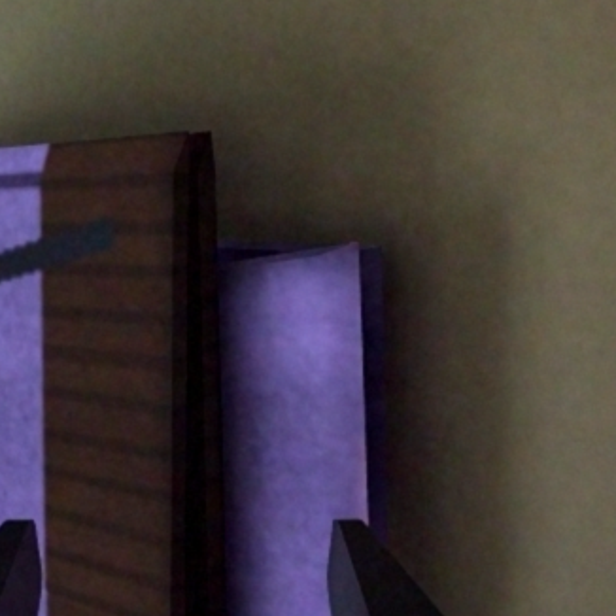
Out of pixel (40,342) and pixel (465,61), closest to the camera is pixel (465,61).
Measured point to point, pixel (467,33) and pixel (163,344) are 6.2 centimeters apart.
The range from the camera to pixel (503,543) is 15.5 centimeters.
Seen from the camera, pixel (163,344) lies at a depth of 16.9 centimeters.
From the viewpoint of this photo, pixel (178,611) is 17.0 centimeters away.
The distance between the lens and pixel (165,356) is 16.9 centimeters.
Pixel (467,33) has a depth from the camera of 15.6 centimeters.
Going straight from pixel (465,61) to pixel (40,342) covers 8.3 centimeters.
